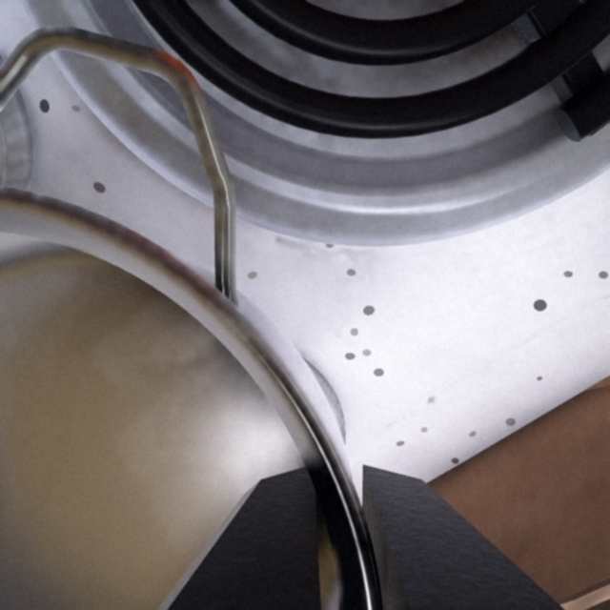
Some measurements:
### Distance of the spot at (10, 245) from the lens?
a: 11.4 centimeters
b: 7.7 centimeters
b: 7.7 centimeters

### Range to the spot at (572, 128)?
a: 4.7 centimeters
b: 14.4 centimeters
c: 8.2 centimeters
c: 8.2 centimeters

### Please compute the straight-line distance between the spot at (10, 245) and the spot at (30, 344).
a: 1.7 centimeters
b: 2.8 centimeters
a: 1.7 centimeters

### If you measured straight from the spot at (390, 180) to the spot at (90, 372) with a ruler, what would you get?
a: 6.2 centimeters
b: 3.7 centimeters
a: 6.2 centimeters

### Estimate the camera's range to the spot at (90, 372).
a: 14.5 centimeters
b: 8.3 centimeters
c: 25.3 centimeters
b: 8.3 centimeters

